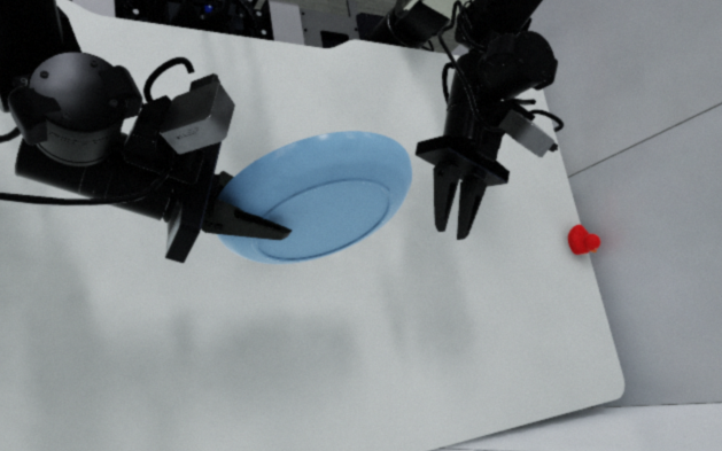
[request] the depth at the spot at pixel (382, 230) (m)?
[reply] 0.783 meters
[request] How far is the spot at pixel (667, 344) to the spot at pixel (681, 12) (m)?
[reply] 0.501 meters
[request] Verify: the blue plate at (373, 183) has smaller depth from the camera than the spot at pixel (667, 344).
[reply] yes
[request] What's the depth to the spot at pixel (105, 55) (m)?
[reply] 0.670 meters
